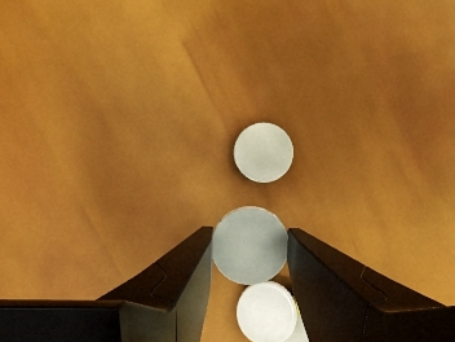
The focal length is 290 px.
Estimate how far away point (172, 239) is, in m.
0.142
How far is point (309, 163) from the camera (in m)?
0.144
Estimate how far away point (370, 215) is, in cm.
14.7
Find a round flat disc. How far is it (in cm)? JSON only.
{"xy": [241, 251], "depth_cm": 10.5}
